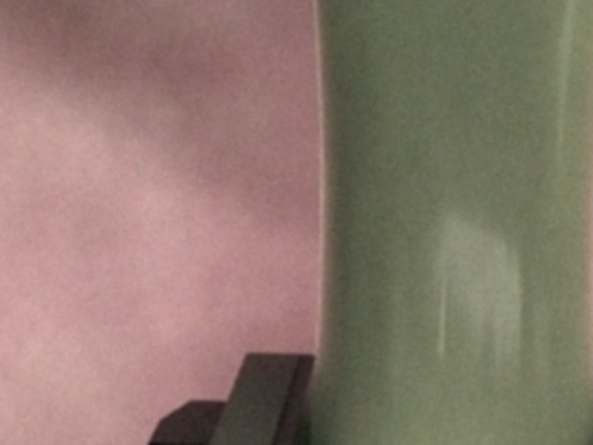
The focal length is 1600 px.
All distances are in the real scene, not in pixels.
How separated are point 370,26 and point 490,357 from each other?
1.09 inches

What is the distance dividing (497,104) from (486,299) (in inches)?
0.61

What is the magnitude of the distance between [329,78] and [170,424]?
4.0 centimetres

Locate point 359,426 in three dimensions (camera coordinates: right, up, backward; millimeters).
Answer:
(5, -17, -130)

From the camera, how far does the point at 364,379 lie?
128 millimetres

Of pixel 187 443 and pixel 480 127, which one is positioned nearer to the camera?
pixel 480 127

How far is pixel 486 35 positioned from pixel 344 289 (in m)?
0.023

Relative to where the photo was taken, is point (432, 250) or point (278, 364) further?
point (278, 364)

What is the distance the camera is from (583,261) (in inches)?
4.90

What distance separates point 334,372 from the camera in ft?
0.426

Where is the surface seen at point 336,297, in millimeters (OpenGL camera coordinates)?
(3, -6, -127)

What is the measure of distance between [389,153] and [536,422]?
0.026 meters

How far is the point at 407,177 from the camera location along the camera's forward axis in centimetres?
12.0

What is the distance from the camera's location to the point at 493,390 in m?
0.126

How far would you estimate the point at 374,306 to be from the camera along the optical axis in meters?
0.124

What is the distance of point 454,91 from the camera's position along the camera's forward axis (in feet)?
0.386

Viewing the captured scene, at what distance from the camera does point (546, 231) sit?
121mm

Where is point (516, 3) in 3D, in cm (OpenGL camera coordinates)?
(1.6, 1.6, -11.6)

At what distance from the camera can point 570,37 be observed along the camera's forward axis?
11.8cm
